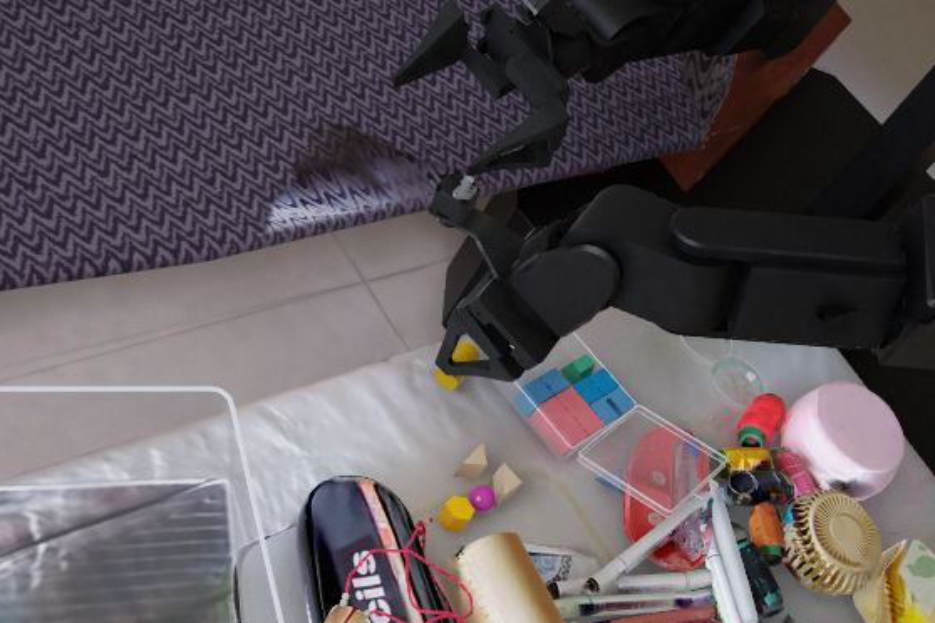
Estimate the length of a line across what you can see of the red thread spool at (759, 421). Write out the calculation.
Real size: about 3.3 cm
Edges: (744, 412), (778, 432)
Apparent size = sqrt((778 - 744)^2 + (432 - 412)^2) = 39 px
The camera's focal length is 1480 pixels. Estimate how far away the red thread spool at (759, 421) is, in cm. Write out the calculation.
Depth = focal length * real size / apparent size = 1480 * 3.3 / 39 = 125.2 cm
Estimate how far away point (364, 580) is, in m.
0.959
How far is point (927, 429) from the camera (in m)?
1.580
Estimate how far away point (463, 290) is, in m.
1.648
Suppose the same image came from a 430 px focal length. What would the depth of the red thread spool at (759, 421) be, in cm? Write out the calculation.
Depth = focal length * real size / apparent size = 430 * 3.3 / 39 = 36.4 cm
